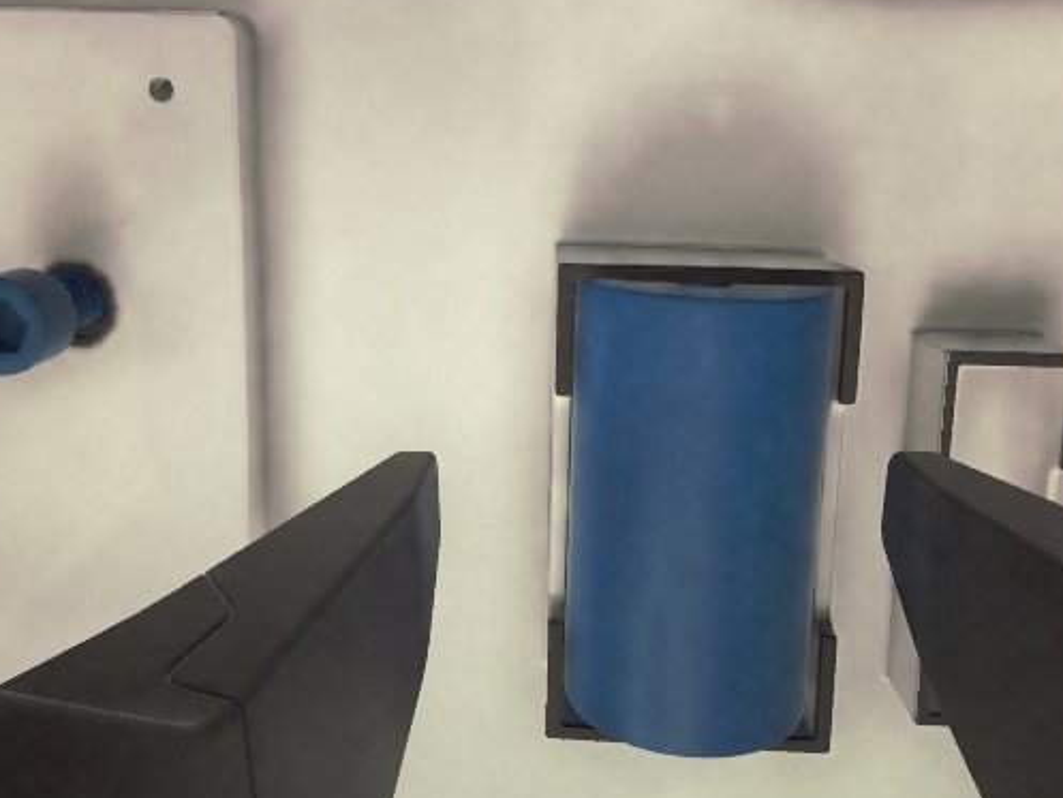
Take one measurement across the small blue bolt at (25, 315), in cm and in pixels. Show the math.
Real span: about 1.2 cm
Edge pixels: (4, 272), (48, 360)
Span in the image = sqrt((48 - 4)^2 + (360 - 272)^2) = 98 px
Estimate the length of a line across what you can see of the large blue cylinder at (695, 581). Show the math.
Real span: about 5.9 cm
Edge pixels: (689, 757), (706, 282)
Span in the image = sqrt((706 - 689)^2 + (757 - 282)^2) = 475 px
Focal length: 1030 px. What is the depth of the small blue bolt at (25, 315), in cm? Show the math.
Distance from the camera = focal length * real span / span in the image = 1030 * 1.2 / 98 = 12.6 cm
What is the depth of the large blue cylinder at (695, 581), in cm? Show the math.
Distance from the camera = focal length * real span / span in the image = 1030 * 5.9 / 475 = 12.8 cm
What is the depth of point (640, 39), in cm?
14.3
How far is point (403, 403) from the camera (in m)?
0.15
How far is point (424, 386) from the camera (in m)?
0.15
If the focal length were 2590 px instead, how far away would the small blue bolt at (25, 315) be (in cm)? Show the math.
Distance from the camera = focal length * real span / span in the image = 2590 * 1.2 / 98 = 31.7 cm
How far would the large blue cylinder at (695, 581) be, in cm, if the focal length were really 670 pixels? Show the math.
Distance from the camera = focal length * real span / span in the image = 670 * 5.9 / 475 = 8.3 cm
